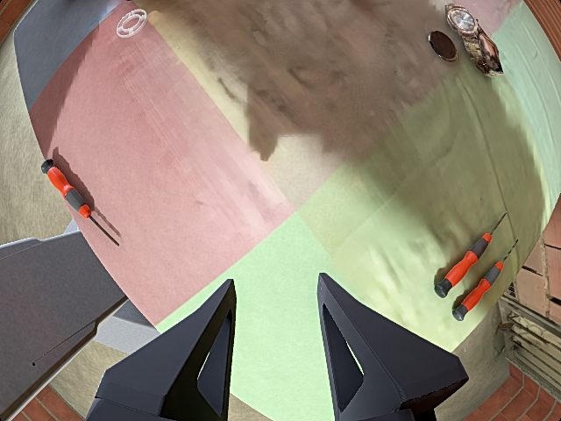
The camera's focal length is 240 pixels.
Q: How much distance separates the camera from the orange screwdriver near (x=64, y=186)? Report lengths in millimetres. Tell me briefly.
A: About 159 mm.
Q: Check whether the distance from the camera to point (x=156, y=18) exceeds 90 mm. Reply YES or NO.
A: YES.
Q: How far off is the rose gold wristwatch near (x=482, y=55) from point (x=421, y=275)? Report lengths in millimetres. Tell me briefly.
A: ~245 mm
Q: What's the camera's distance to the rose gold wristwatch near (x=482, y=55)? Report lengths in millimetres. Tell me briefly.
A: That's 154 mm.
